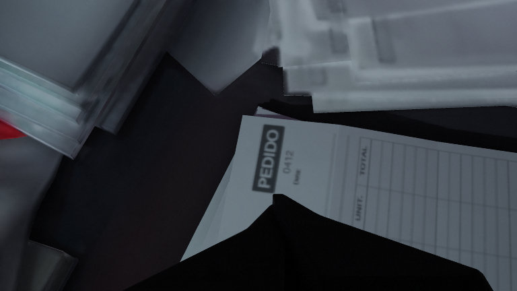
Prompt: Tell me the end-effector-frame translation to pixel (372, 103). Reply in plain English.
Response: Shift 5.4 centimeters right, 1.7 centimeters down and 14.4 centimeters forward.

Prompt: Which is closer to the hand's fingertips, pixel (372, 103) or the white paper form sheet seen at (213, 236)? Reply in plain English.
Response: the white paper form sheet seen at (213, 236)

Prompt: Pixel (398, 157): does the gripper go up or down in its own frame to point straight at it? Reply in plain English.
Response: Go down.

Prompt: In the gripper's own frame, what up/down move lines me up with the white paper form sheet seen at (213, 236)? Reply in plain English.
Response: The gripper should go 6.6 centimeters down.

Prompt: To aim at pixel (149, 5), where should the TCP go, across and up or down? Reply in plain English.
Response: That's 6.0 centimeters left and 3.1 centimeters up.

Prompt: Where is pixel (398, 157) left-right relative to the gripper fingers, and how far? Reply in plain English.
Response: From here, 6.4 centimeters right.

